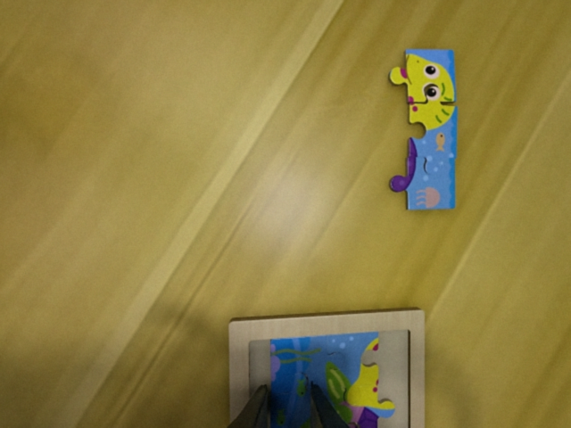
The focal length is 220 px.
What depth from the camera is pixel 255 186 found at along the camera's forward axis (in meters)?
0.115

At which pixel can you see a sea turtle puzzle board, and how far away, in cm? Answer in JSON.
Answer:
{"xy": [408, 323], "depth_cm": 12.1}

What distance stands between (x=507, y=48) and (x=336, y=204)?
141mm

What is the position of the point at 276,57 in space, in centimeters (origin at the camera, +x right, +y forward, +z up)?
(-0.5, 11.6, 8.4)

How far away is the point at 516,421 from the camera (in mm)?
134

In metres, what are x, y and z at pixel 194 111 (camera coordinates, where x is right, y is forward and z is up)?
(-0.047, 0.112, 0.053)

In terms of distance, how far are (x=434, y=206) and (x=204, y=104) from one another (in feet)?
0.452

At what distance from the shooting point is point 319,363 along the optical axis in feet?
0.379

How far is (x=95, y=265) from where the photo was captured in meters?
0.108

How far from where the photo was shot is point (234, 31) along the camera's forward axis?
11.3cm

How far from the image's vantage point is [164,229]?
0.111m

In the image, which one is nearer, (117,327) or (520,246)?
(117,327)

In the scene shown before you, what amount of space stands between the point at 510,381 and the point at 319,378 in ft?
0.403

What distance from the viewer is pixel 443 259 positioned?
0.128 metres

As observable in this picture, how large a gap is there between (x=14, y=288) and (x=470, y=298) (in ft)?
0.797

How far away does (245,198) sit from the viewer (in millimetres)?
115

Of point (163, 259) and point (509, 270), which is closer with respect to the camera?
point (163, 259)
